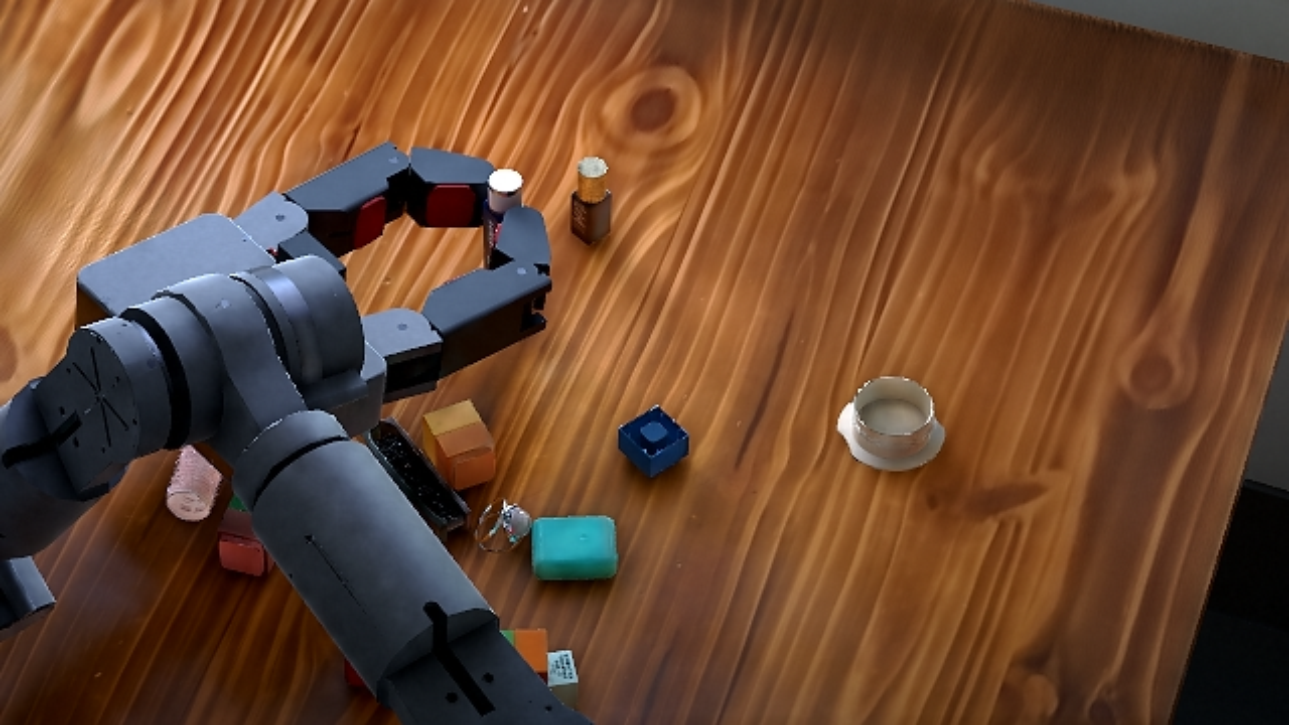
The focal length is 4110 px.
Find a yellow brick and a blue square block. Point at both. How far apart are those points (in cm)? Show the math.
Yellow brick: pixel (434, 427), depth ≈ 254.1 cm
Blue square block: pixel (663, 448), depth ≈ 255.9 cm
Gap across the image ≈ 14.3 cm
Depth gap = 255.9 − 254.1 = 1.8 cm
Distance = √(gap across the image² + depth gap²) = √(14.3² + 1.8²) = 14.4 cm
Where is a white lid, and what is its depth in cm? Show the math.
Pixel: (899, 438)
Edges: (868, 382), (911, 468)
Size in the image = √((911 − 868)² + (468 − 382)²) = 96 px
Real size ≈ 6.3 cm
Distance from the camera = focal length × real size / size in the image = 4110 × 6.3 / 96 = 269.7 cm
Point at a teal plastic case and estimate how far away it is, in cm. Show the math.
Pixel: (560, 554)
Edges: (531, 549), (615, 546)
Size in the image = √((615 − 531)² + (549 − 546)²) = 84 px
Real size ≈ 5.1 cm
Distance from the camera = focal length × real size / size in the image = 4110 × 5.1 / 84 = 249.5 cm
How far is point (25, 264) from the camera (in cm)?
267.2
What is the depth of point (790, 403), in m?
2.604
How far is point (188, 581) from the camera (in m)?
2.496
